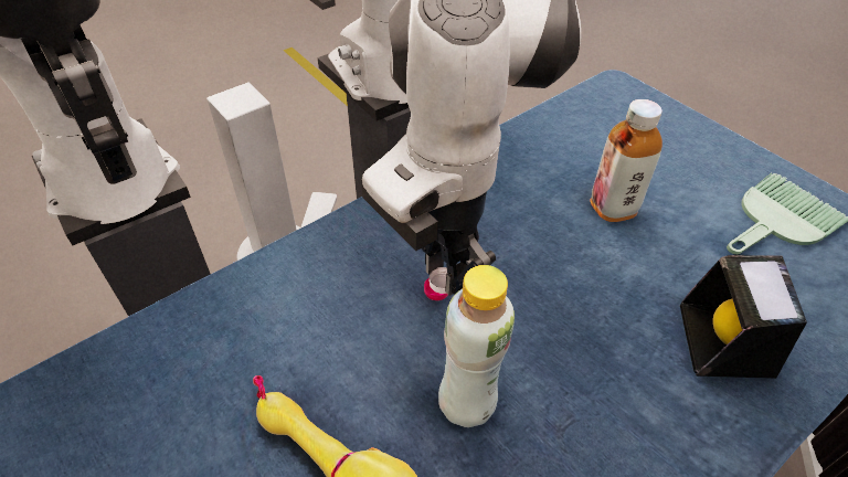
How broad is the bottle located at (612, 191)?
roughly 7.1 cm
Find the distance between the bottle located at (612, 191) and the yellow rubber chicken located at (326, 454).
roughly 51.2 cm
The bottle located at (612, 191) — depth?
roughly 83.8 cm
